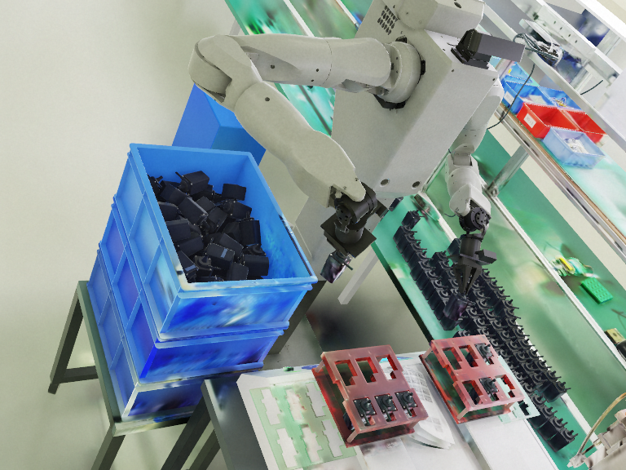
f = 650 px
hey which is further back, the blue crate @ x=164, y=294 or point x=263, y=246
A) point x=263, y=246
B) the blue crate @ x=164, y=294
A) point x=263, y=246
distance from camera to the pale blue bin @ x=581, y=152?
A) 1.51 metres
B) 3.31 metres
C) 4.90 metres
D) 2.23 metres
D) 2.23 metres
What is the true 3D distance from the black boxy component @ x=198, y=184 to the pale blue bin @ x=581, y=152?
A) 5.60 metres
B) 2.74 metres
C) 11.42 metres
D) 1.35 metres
D) 1.35 metres
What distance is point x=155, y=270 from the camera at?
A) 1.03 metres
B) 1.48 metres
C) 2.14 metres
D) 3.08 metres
B) 1.48 metres
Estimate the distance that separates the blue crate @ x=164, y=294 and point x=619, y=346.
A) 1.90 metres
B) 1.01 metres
A) 1.90 metres
